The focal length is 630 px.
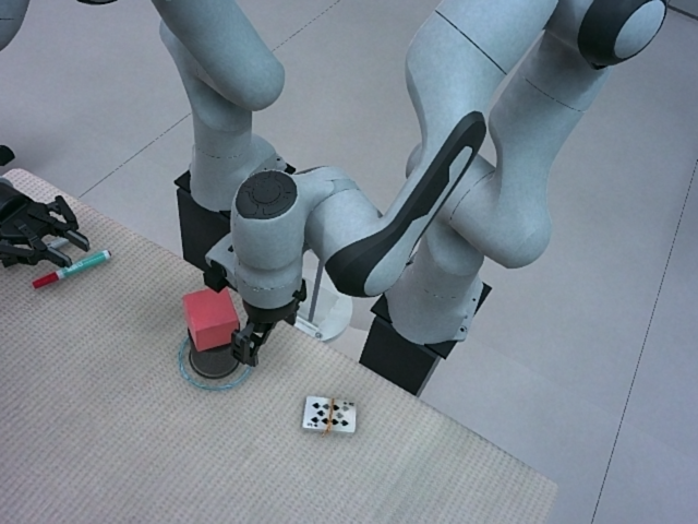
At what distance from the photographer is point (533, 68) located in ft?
2.672

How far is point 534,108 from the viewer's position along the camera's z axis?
82.1 centimetres

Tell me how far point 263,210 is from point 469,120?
0.806ft

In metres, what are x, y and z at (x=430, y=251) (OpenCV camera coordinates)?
(0.132, -0.017, 1.018)

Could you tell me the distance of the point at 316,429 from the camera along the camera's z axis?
3.412ft

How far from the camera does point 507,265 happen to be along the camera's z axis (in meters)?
0.912

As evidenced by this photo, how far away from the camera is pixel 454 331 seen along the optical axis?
1.169 m

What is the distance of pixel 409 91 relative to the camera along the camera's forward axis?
710mm

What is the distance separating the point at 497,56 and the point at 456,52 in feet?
0.148

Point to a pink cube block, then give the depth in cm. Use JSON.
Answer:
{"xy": [220, 318], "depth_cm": 96.2}

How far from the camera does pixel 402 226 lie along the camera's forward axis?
70.5 centimetres

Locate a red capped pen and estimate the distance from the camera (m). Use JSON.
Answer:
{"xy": [84, 265], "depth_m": 1.158}

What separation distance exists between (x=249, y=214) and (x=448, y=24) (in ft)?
0.973

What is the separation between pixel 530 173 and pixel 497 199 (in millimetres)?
56

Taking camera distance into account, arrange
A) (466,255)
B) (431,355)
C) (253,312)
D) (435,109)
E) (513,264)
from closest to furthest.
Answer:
(435,109), (253,312), (513,264), (466,255), (431,355)

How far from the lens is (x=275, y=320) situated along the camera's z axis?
854mm

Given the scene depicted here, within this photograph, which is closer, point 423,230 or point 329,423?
point 423,230

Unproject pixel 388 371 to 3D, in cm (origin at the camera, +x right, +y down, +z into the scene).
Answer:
(8.3, 22.8, 130.0)

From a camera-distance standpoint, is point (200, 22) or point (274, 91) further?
point (274, 91)
